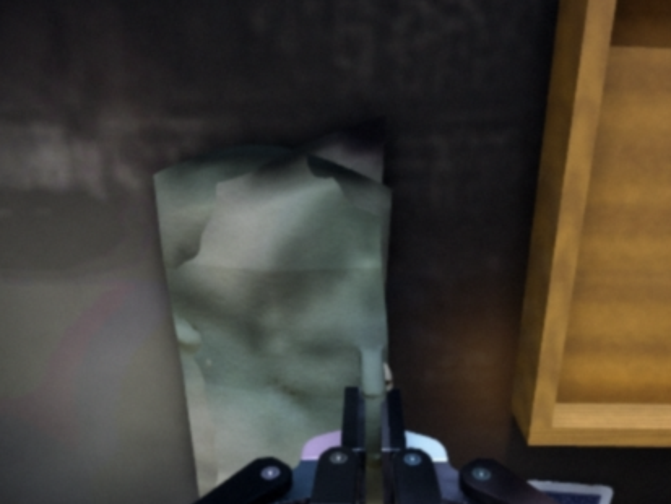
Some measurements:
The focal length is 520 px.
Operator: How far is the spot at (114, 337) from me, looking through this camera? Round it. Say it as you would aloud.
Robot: Twenty-two centimetres
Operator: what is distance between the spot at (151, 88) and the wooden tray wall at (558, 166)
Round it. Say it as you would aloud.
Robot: Fourteen centimetres
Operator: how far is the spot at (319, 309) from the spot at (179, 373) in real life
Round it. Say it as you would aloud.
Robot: Seven centimetres
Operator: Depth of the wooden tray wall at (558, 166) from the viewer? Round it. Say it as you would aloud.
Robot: Seventeen centimetres
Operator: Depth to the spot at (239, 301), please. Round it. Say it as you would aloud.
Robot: Nineteen centimetres
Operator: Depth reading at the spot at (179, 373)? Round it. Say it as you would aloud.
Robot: Twenty-two centimetres
